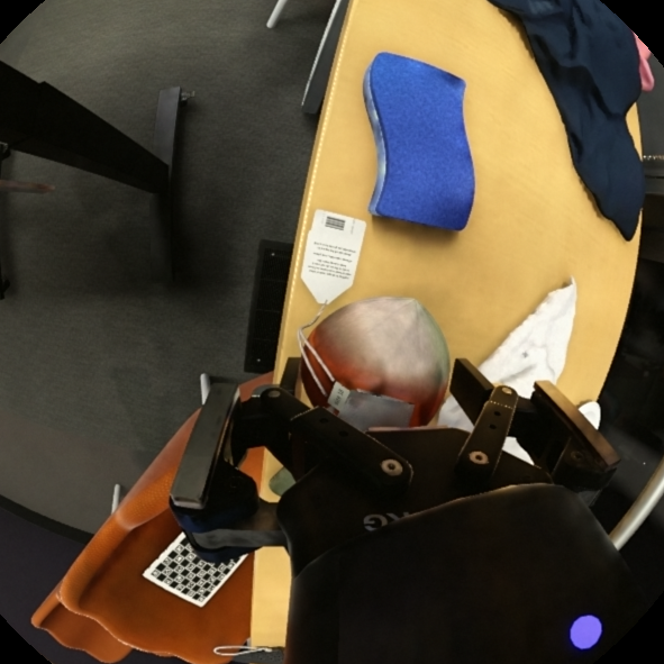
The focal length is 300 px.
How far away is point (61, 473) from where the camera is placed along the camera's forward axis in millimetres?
920

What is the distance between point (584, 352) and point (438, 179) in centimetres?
29.1

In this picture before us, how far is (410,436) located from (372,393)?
0.099ft

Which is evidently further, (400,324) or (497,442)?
(400,324)

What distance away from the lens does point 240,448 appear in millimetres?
108

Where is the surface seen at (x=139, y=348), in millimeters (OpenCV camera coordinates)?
(-652, 59, 862)

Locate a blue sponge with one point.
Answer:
(420, 185)

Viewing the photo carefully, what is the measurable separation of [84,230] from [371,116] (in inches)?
40.27

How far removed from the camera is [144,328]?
2.776ft

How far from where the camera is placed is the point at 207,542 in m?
0.060

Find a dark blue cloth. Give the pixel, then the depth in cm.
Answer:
[603,152], 17.1 cm

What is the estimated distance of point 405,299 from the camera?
0.443ft

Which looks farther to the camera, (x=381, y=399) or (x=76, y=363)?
(x=76, y=363)

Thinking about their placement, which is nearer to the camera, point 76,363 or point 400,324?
point 400,324

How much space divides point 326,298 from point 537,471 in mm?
142

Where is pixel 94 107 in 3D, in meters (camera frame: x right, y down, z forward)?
(-0.794, -0.762, 0.559)

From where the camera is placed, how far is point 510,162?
0.177 metres

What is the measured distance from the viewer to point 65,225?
26.27 inches

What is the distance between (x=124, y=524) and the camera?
0.280 m
